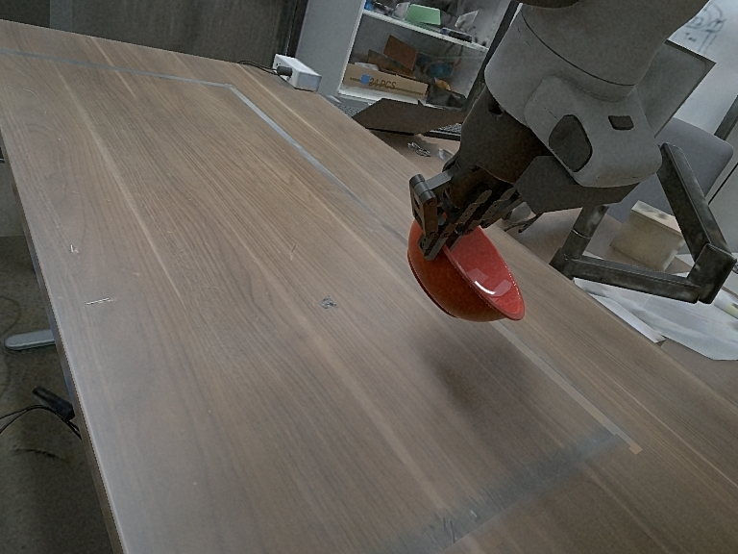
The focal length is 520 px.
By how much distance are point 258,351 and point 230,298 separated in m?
0.08

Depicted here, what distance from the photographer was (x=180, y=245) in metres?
0.59

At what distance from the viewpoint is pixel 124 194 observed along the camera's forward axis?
64.1 centimetres

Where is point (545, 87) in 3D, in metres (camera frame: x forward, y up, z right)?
(0.309, 0.114, 0.106)

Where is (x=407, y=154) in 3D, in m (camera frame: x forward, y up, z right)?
(1.370, 0.325, 0.103)

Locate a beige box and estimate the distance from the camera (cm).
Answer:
(661, 249), 121.7 cm

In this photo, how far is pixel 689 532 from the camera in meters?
0.47

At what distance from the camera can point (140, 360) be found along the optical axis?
43.2 centimetres

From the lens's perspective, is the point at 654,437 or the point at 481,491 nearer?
the point at 481,491

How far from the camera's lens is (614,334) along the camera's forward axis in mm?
754

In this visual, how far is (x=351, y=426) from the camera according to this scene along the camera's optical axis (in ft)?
1.46

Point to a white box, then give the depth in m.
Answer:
(303, 79), 1.329 m

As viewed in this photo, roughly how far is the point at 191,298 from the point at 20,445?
104.4cm

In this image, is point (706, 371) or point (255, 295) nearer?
point (255, 295)

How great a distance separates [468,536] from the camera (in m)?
0.39

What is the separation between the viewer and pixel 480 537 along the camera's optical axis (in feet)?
1.29

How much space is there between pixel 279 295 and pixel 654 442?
0.44m

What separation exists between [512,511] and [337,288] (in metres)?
0.31

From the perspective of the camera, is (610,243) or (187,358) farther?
(610,243)
